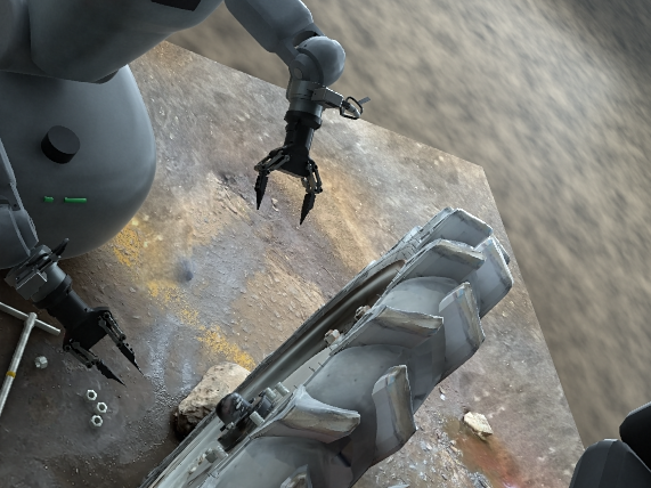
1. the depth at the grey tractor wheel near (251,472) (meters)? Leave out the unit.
0.92
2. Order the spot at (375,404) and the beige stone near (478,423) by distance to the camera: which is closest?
spot at (375,404)
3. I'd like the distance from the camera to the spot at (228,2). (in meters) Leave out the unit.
1.71
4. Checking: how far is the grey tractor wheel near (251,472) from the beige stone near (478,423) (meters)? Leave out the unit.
1.65
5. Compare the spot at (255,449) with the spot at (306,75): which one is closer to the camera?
spot at (255,449)
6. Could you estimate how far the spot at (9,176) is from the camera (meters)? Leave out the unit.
1.33
